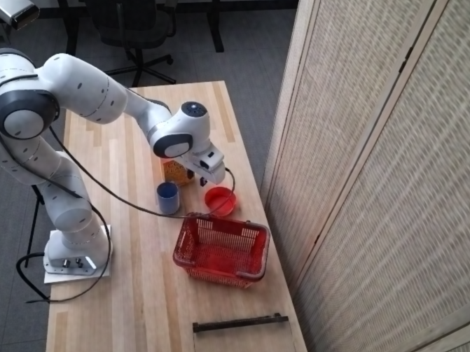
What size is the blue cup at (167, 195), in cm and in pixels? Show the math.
True size ≈ 11.9 cm
Edges: (166, 182), (169, 214)
Size in pixels = sqrt((169 - 166)^2 + (214 - 182)^2) = 32 px
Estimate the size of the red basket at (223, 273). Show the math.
True size ≈ 28.1 cm
Edges: (177, 239), (266, 258)
Size in pixels = sqrt((266 - 177)^2 + (258 - 239)^2) = 91 px
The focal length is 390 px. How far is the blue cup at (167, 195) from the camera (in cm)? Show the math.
Depth = focal length * true size / size in pixels = 390 * 11.9 / 32 = 145.0 cm
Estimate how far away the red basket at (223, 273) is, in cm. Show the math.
Depth = focal length * true size / size in pixels = 390 * 28.1 / 91 = 120.4 cm
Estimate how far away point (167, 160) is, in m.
1.380
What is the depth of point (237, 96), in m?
3.091
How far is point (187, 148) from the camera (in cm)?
105.3
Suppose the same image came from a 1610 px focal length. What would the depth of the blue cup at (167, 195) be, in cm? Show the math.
Depth = focal length * true size / size in pixels = 1610 * 11.9 / 32 = 598.7 cm
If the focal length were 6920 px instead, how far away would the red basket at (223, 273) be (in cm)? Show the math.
Depth = focal length * true size / size in pixels = 6920 * 28.1 / 91 = 2136.8 cm
